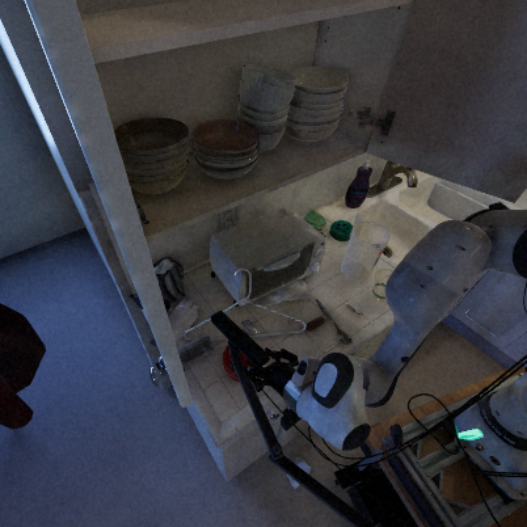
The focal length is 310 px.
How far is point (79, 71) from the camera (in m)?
0.141
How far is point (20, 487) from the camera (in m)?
1.575
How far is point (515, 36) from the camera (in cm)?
60.8
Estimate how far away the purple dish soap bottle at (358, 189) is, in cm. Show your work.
Real size ≈ 20.1 cm
Edges: (352, 208), (365, 169)
Apparent size = √((365 − 352)² + (208 − 169)²) = 41 px
Distance = focal length × real size ÷ apparent size = 310 × 20.1 ÷ 41 = 152.0 cm
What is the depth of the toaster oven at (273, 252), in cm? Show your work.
Real size ≈ 44.8 cm
Edges: (211, 276), (321, 234)
Apparent size = √((321 − 211)² + (276 − 234)²) = 118 px
Distance = focal length × real size ÷ apparent size = 310 × 44.8 ÷ 118 = 117.7 cm
